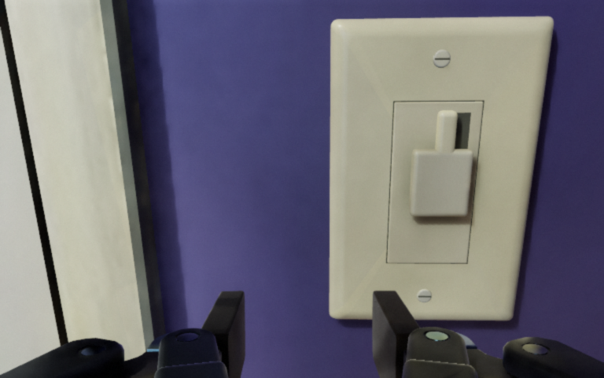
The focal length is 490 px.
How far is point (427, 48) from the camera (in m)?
0.176
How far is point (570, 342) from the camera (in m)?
0.220
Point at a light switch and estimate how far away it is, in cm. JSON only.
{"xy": [401, 61], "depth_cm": 17.8}
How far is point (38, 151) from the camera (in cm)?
20.1
